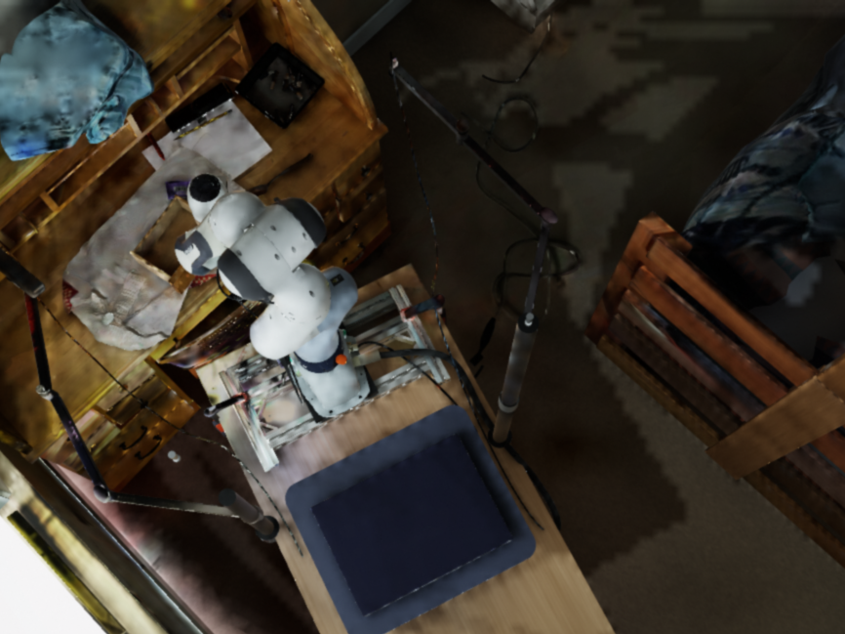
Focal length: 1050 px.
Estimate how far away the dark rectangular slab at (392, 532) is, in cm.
226.4
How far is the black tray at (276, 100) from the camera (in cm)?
281.1
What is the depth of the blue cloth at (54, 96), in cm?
227.6
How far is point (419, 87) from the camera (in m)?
2.340
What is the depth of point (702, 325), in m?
2.620
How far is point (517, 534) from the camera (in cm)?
228.2
